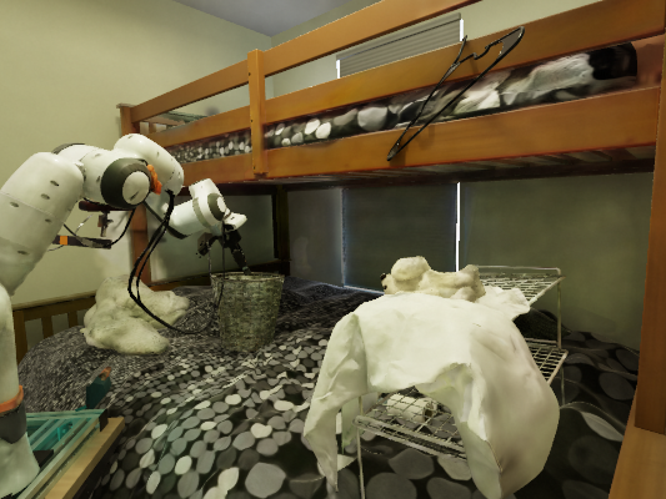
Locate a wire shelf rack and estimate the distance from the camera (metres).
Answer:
(384, 424), 0.664 metres

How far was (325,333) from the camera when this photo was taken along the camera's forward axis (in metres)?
1.576

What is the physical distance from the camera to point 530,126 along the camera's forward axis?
77.5 cm

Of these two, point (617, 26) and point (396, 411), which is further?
point (396, 411)

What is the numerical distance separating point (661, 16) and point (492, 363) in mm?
615

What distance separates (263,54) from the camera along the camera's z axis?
1.245 metres

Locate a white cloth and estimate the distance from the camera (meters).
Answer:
[516, 428], 0.497 meters

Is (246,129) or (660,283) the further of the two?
(246,129)

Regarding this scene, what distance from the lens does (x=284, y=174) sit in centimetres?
124.2

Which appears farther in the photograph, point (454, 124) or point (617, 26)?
point (454, 124)

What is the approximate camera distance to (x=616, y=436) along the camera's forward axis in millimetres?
826

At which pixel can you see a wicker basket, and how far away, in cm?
(249, 341), 143.7 cm

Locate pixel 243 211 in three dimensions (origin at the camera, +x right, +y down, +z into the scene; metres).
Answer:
(-0.607, -0.257, 2.642)

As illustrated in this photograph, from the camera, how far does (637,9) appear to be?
656 millimetres

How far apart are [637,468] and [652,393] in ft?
0.481

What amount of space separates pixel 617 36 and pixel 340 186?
175.7 cm

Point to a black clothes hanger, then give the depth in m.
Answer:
(514,38), 0.619 m

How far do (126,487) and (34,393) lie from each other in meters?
0.792

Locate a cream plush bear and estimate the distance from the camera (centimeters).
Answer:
(460, 283), 69.4 centimeters

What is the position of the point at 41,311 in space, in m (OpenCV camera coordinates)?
(-1.268, 0.269, 1.685)

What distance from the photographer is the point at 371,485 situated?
2.491 ft

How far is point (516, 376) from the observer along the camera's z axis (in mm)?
526
